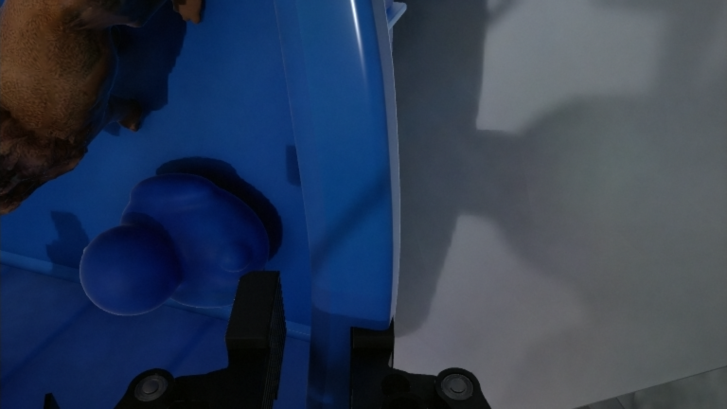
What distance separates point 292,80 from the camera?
0.271ft

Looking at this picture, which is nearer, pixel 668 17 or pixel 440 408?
pixel 440 408

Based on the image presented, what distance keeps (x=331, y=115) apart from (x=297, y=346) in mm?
133

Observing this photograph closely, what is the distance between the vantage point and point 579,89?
0.505ft

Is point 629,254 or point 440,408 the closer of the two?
point 440,408

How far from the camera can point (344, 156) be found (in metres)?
0.086

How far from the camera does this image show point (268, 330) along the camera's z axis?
104mm

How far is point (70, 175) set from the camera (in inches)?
8.18

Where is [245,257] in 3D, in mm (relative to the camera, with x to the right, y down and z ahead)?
(-35, 16, 169)

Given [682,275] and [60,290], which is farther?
[60,290]

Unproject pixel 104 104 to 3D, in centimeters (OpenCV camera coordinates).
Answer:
(-6.8, -2.6, 15.0)

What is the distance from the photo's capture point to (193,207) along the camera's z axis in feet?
0.560

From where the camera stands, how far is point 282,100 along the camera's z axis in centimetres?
16.5

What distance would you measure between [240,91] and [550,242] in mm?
105

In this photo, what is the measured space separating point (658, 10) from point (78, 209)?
0.201 metres

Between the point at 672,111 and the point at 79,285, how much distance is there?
21.6 centimetres

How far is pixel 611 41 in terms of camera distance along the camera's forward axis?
0.146 meters
